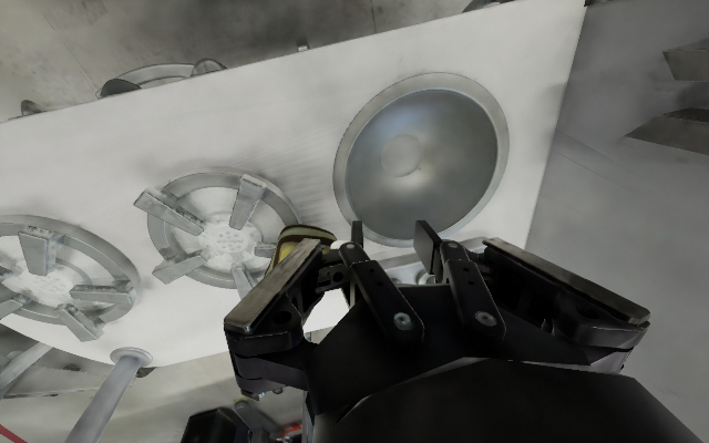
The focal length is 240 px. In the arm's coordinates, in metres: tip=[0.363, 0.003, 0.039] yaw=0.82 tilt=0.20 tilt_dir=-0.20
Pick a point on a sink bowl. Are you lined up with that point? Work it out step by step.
Sink bowl: at (409, 147)
Spot straight below the gripper: (363, 175)
Error right in the picture ≈ 0.054 m
Error up in the picture ≈ 0.024 m
Picture right, in the arm's axes = (cos(yaw), sin(yaw)) = (cos(0.82), sin(0.82)) = (0.682, 0.731)
Picture up, in the arm's axes = (-sin(yaw), cos(yaw)) = (-0.731, 0.682)
Move = error right × picture right + error up × picture up = 0.054 × (0.682, 0.731) + 0.024 × (-0.731, 0.682) = (0.019, 0.056) m
New position = tip + move = (0.363, 0.003) + (0.019, 0.056) = (0.382, 0.059) m
Distance to move = √(0.019² + 0.056²) = 0.059 m
Lined up (within 0.02 m)? 0.059 ≥ 0.02, so no
